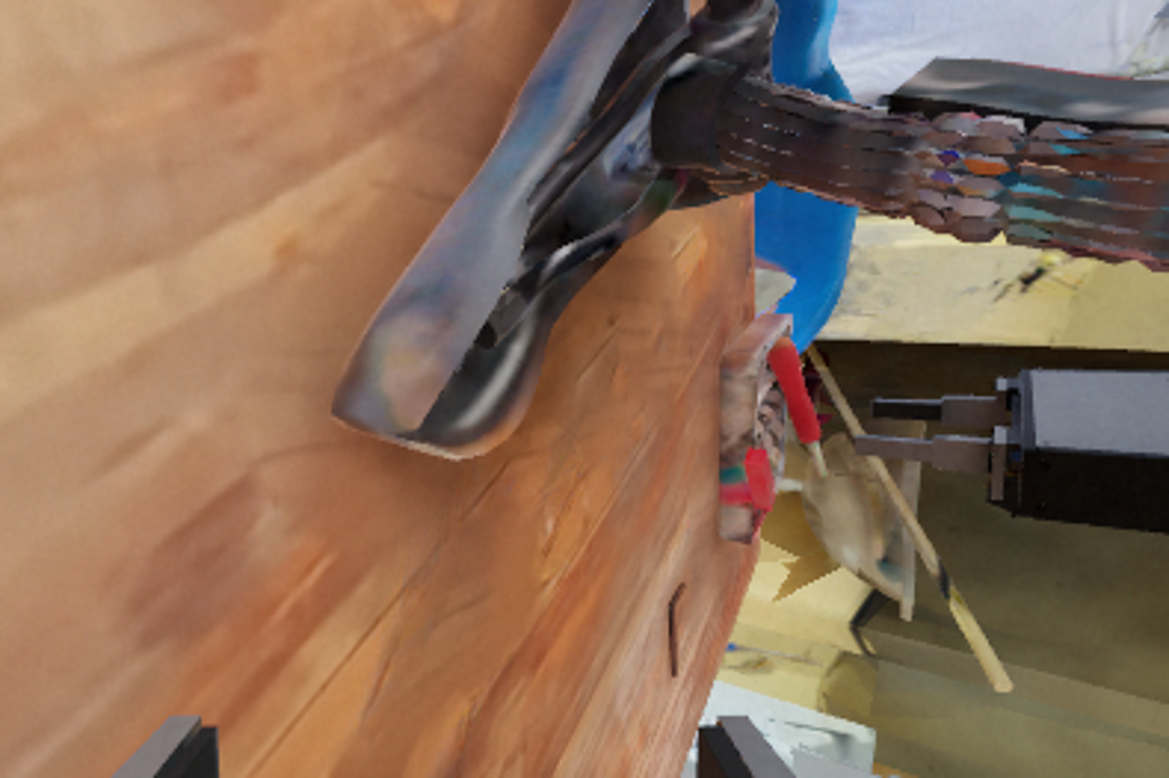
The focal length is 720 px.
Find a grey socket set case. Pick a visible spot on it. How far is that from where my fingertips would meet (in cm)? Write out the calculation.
Where the fingertips would meet: pixel (459, 768), depth ≈ 9.6 cm
Grey socket set case: pixel (741, 394), depth ≈ 49.2 cm
Ahead = object depth - fingertip depth = 49.2 - 9.6 = 39.6 cm
Right of the fingertips ≈ 17.4 cm
Down from the fingertips ≈ -5.4 cm
Straight-line distance = √(ahead² + right² + down²) = √(39.6² + 17.4² + (-5.4)²) = 43.6 cm
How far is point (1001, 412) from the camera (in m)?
0.502
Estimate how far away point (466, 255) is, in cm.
16.1
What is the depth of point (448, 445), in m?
0.160
